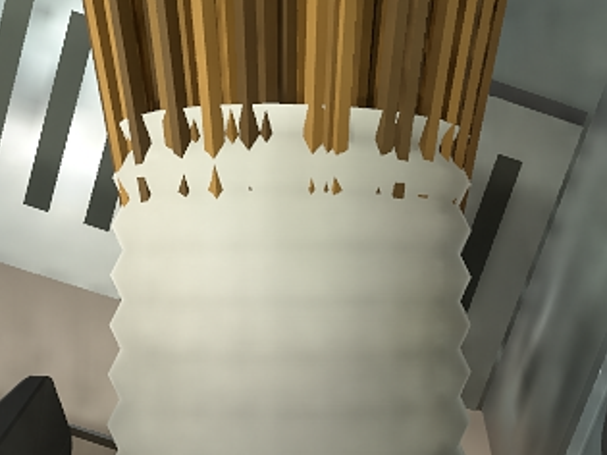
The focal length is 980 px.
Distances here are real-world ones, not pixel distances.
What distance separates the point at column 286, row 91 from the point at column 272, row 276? Straight line: 0.020 meters.
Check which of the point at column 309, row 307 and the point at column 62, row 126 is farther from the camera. the point at column 62, row 126
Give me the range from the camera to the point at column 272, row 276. Approximately 0.104 meters.
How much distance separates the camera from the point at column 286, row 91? The depth is 0.106 meters.
